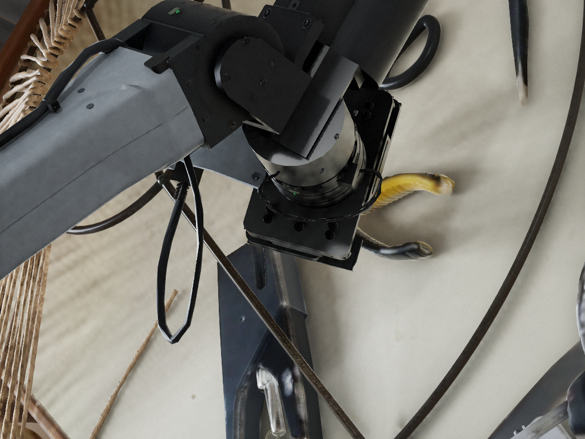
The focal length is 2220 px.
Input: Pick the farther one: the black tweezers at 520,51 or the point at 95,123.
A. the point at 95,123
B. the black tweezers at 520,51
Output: B. the black tweezers at 520,51
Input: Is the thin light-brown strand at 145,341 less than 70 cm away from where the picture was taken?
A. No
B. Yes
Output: A. No
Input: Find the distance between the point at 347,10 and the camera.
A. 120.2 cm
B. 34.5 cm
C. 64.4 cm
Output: A. 120.2 cm
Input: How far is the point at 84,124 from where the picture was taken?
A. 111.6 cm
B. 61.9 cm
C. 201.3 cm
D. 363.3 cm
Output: A. 111.6 cm
